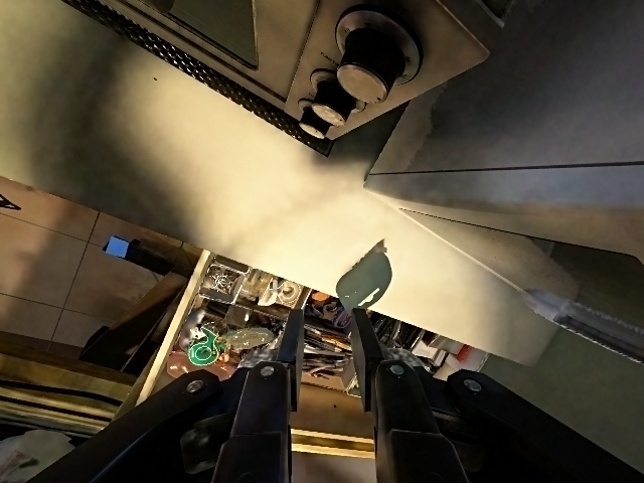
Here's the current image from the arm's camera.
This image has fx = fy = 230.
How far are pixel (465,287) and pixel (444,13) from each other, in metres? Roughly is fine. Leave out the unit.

0.48

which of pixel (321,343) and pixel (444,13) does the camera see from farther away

pixel (321,343)

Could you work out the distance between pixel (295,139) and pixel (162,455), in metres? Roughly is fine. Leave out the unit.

0.32

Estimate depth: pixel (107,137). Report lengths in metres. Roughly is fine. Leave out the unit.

0.26

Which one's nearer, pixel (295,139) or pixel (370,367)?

pixel (370,367)

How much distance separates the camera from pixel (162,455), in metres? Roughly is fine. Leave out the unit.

0.06

